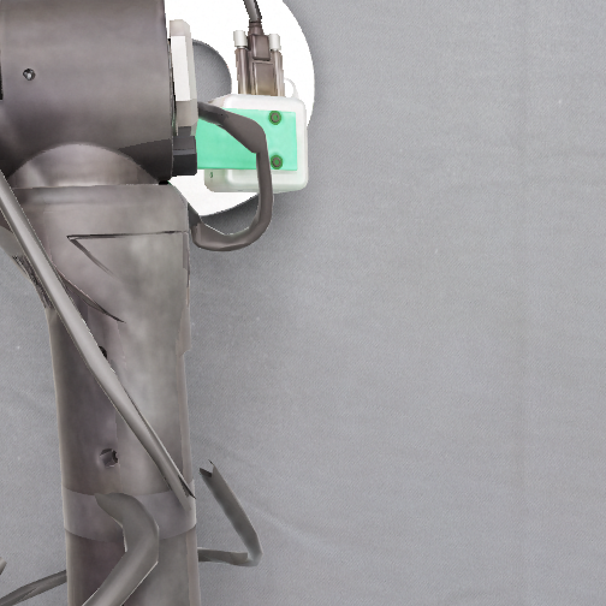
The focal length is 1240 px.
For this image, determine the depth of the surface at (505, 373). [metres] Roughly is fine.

0.65 m.

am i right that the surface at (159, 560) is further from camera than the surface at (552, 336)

No.

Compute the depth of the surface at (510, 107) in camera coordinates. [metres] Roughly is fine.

0.64 m.

